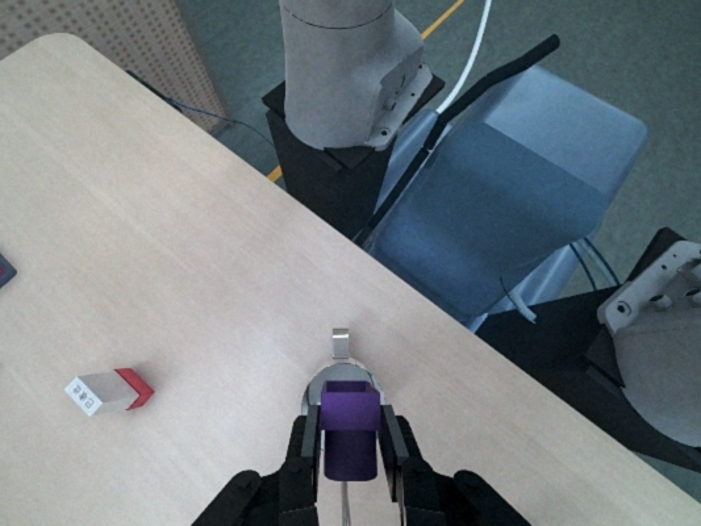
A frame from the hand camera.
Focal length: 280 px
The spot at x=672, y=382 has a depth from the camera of 27 cm.
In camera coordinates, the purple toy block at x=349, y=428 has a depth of 15 cm.
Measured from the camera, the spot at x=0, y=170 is 34 cm away.
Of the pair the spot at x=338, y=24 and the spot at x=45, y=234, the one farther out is the spot at x=45, y=234.
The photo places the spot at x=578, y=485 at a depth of 28 cm.
